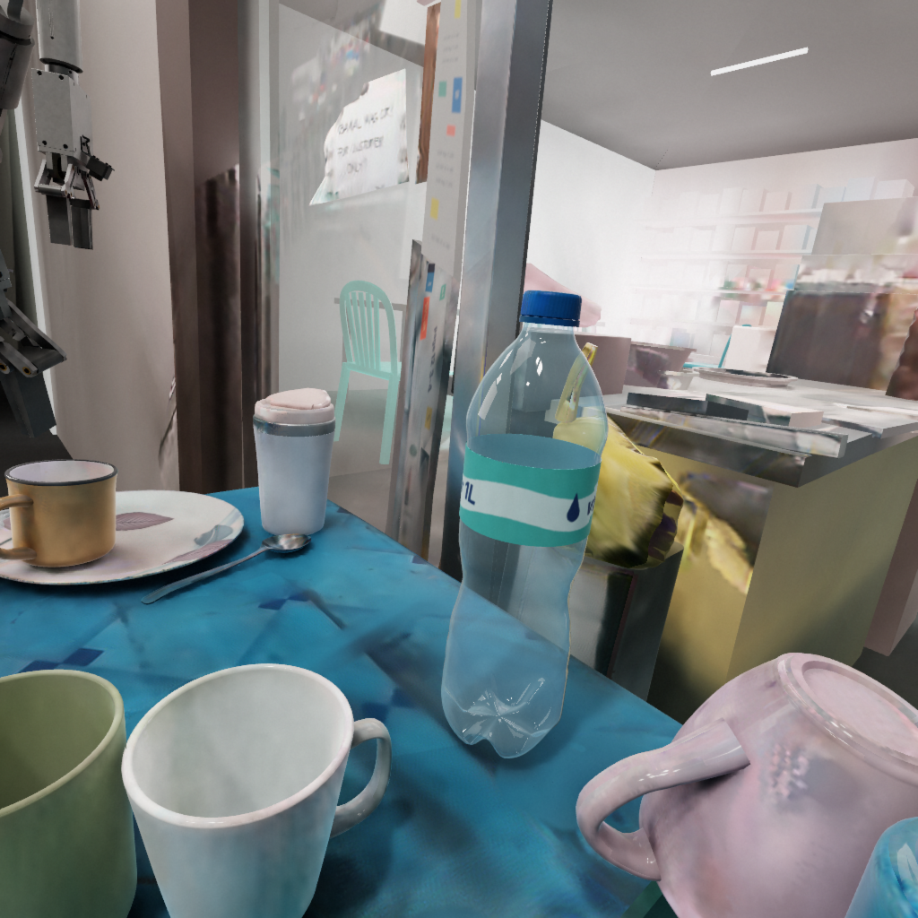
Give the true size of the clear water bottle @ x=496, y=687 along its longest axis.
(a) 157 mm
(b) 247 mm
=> b
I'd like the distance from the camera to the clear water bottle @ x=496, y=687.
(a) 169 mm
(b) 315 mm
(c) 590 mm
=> b
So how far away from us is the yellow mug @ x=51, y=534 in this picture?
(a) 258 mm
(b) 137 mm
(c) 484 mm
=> c
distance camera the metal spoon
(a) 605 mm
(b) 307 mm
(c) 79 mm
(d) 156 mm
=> a
